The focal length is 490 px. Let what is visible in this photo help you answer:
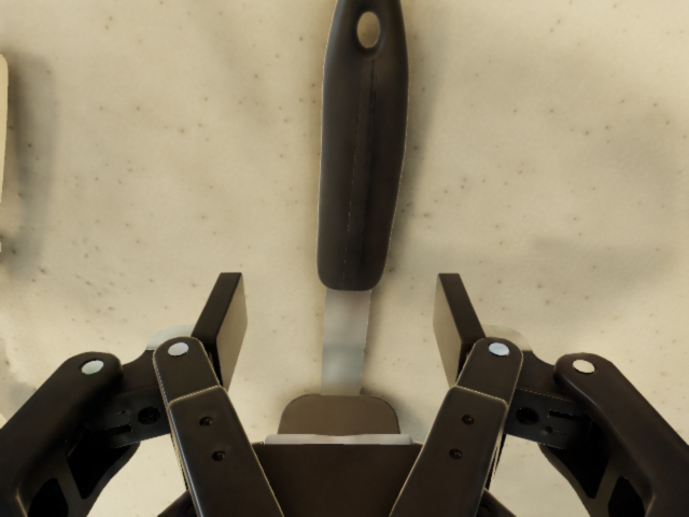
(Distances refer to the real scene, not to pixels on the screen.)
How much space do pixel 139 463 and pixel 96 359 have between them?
0.202 metres

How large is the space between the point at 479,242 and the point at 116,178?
0.516 feet

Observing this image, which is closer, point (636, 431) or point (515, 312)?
point (636, 431)

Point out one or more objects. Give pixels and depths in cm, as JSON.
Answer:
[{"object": "spatula", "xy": [351, 151], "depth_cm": 18.4}]

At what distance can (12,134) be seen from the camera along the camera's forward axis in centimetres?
19.6

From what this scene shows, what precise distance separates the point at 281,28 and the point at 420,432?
0.214m

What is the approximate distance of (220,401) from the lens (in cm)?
9.9

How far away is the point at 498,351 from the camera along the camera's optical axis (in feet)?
0.391

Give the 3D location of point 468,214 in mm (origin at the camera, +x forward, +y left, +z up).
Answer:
(213, -54, 19)

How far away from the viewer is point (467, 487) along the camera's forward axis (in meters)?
0.082

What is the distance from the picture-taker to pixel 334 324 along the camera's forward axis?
9.06 inches

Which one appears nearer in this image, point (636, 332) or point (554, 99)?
point (554, 99)

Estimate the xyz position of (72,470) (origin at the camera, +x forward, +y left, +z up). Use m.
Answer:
(0.114, 0.063, -0.049)

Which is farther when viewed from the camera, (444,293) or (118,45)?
(118,45)

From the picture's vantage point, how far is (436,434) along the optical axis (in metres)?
0.092

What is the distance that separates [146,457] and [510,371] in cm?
24.3

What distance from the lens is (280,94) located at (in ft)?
0.621

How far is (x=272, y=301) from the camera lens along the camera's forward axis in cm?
23.4
